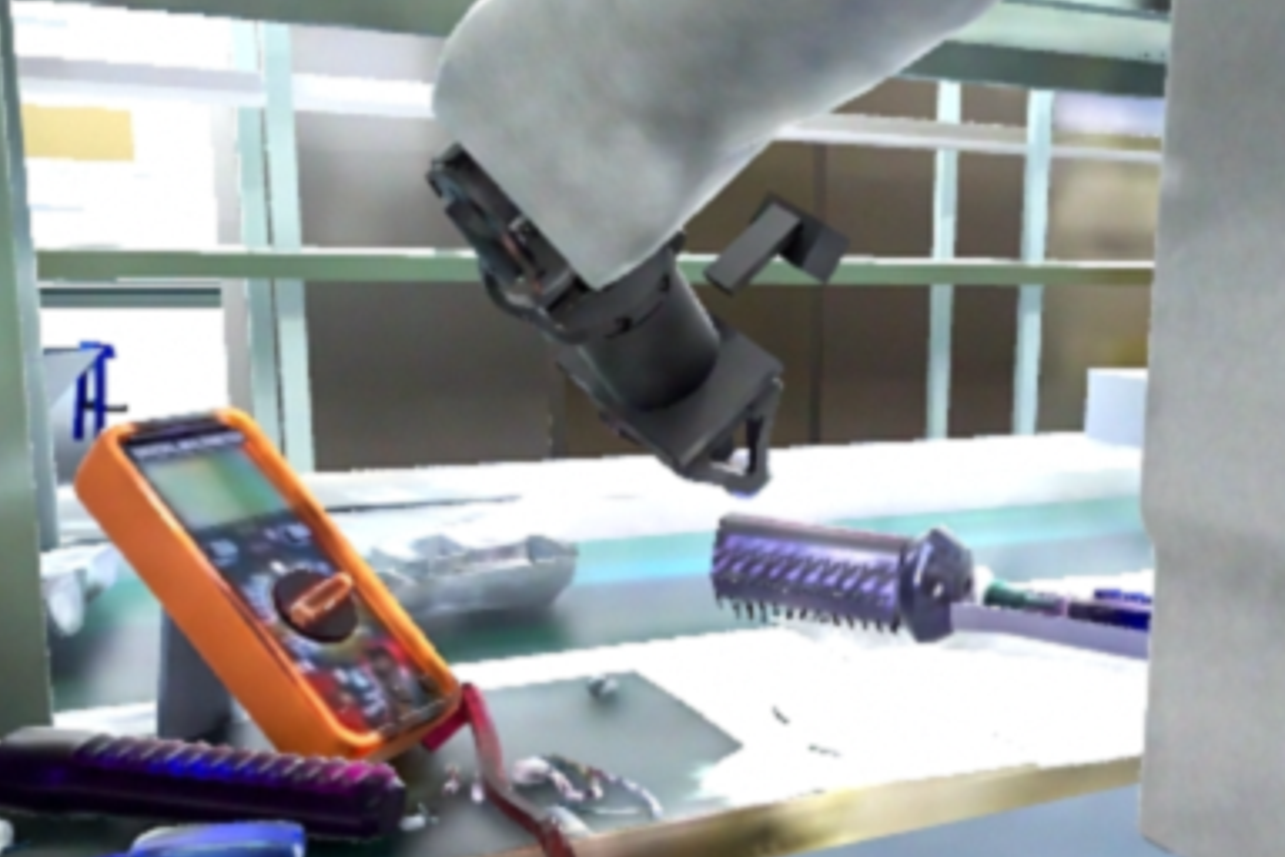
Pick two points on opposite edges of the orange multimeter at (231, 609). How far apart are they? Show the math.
Physical span ~ 10.1 cm
Endpoints: (160, 666), (337, 527)
Span in pixels = sqrt((337 - 160)**2 + (666 - 527)**2) = 225 px
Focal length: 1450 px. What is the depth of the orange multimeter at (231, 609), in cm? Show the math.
Distance = focal length * physical span / span in pixels = 1450 * 10.1 / 225 = 65.1 cm
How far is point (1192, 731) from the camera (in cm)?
52.8
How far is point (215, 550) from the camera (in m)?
0.64
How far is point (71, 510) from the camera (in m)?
1.23
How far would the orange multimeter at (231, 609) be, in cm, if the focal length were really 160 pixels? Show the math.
Distance = focal length * physical span / span in pixels = 160 * 10.1 / 225 = 7.2 cm
